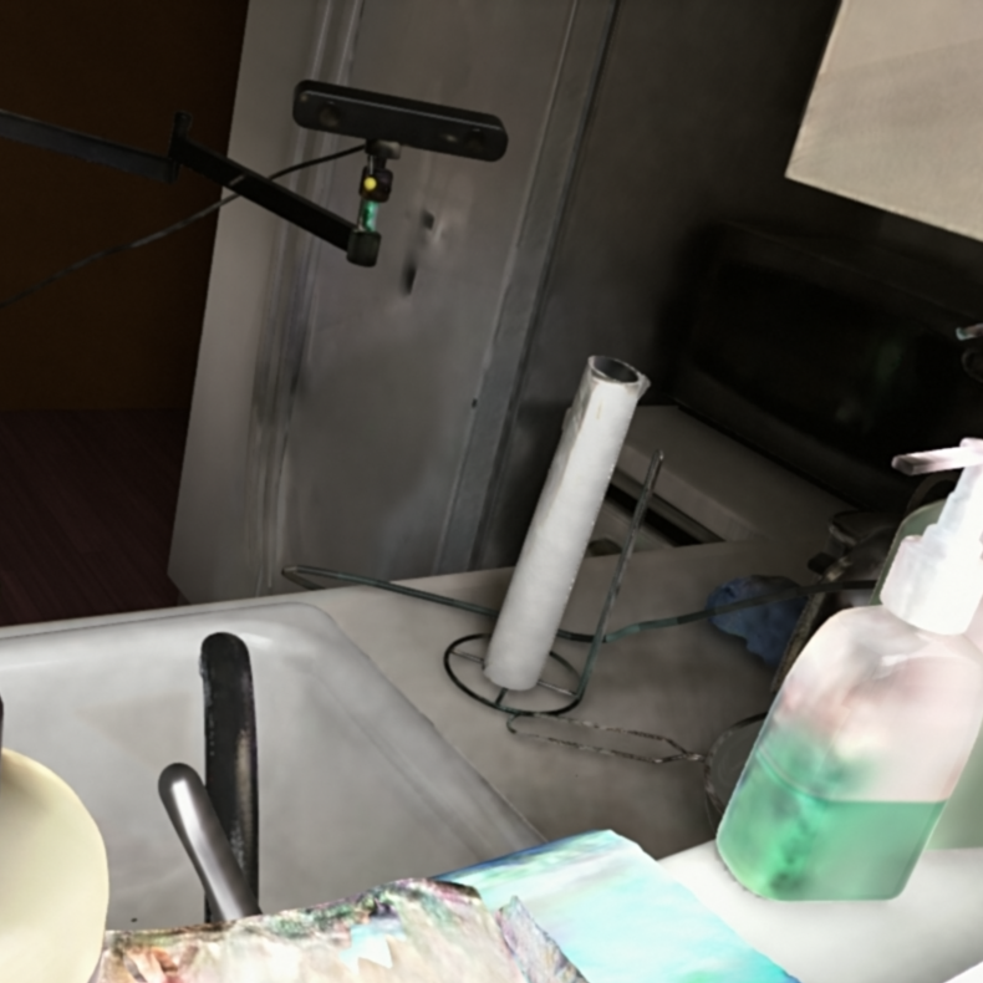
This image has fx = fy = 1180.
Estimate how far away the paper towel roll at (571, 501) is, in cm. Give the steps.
Actual size ≈ 28.7 cm
Edge pixels: (504, 686), (622, 362)
Size in pixels = sqrt((622 - 504)^2 + (686 - 362)^2) = 345 px
Depth = focal length * actual size / size in pixels = 1180 * 28.7 / 345 = 98.2 cm
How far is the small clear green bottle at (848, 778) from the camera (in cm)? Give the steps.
Actual size ≈ 10.6 cm
Edge pixels: (794, 901), (916, 626)
Size in pixels = sqrt((916 - 794)^2 + (901 - 626)^2) = 301 px
Depth = focal length * actual size / size in pixels = 1180 * 10.6 / 301 = 41.6 cm
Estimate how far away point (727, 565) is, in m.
1.358
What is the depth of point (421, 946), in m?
0.317
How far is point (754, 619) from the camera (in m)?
1.148
